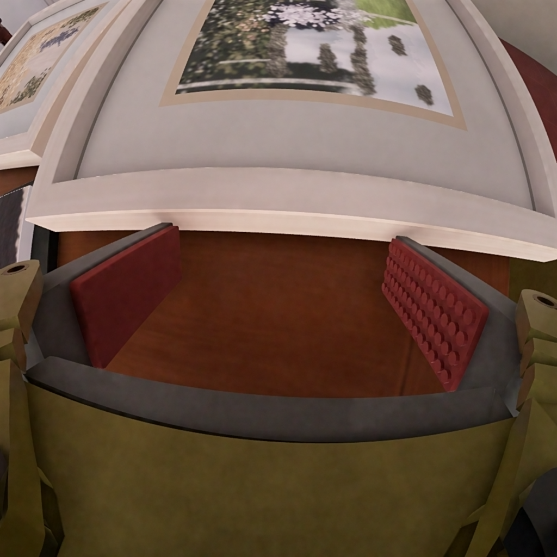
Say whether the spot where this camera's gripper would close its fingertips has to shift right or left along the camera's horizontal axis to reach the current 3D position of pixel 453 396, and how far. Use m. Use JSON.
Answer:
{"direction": "right", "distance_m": 0.016}

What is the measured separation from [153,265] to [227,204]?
0.097 feet

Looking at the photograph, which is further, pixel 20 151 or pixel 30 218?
pixel 20 151

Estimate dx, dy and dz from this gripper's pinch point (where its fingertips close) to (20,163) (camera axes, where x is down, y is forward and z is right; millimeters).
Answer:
(-74, 21, -193)

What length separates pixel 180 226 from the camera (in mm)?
102

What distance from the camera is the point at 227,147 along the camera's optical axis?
0.099 m

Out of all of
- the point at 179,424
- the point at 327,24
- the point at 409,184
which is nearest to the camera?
the point at 179,424

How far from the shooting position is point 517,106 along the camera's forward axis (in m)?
0.091

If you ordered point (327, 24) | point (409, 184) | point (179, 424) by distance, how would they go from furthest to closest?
point (327, 24) → point (409, 184) → point (179, 424)

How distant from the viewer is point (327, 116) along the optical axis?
100mm

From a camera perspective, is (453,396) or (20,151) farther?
(20,151)

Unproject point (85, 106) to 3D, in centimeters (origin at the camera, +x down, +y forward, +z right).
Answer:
(-8.6, 9.6, -9.6)

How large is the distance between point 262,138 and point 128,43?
122 millimetres

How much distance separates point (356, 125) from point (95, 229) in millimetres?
123

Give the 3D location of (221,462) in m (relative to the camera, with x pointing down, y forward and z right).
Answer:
(0.013, 0.016, -0.004)

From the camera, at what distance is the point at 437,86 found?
10.1cm

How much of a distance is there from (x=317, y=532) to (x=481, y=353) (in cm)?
4.9

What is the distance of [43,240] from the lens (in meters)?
0.123

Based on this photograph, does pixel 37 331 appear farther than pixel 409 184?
No

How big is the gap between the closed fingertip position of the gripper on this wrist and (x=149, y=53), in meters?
0.140

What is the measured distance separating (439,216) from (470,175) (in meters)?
0.041

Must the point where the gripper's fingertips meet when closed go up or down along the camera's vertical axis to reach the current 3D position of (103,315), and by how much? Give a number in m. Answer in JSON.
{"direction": "down", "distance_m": 0.019}

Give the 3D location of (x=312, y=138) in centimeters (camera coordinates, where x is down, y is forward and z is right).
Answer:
(-5.5, 9.9, 1.3)

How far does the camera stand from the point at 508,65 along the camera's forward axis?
9.1 centimetres

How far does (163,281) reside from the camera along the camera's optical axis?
0.086m

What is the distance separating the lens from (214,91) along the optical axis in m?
0.103

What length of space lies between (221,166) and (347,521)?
0.107 meters
